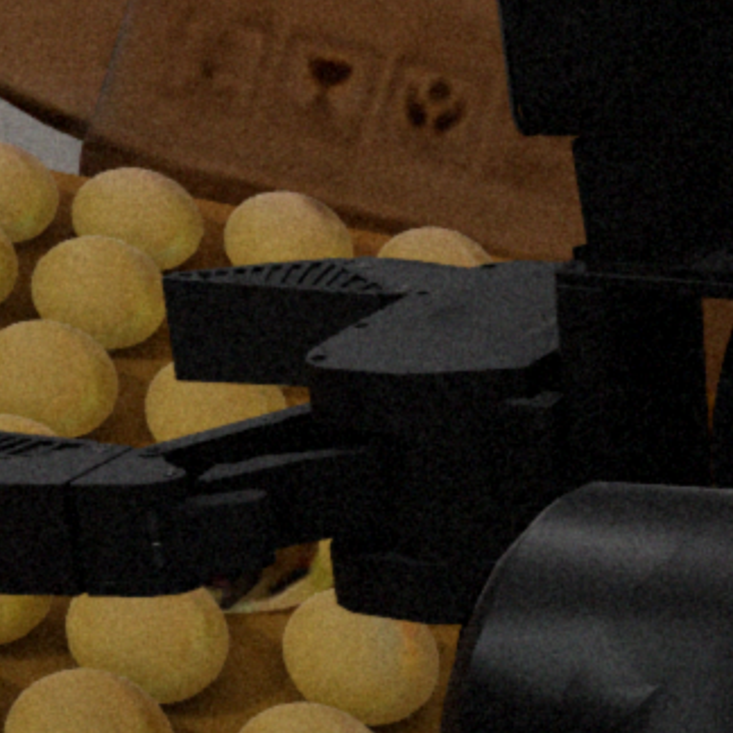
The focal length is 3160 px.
**Estimate, in the real 3D scene, the distance from the spot at x=64, y=272 to the spot at x=516, y=159. In cm, please.**
22.4 cm.

**Quick sanity check: the spot at x=64, y=272 more than 60 cm out from the camera? Write 1 for yes and 0 for no.**
1

**What depth would a depth sensor at the camera report for the spot at x=516, y=159, in cm?**
126.8 cm.

**Which is the more distant of the spot at x=292, y=19 and the spot at x=528, y=480?**
The spot at x=292, y=19.

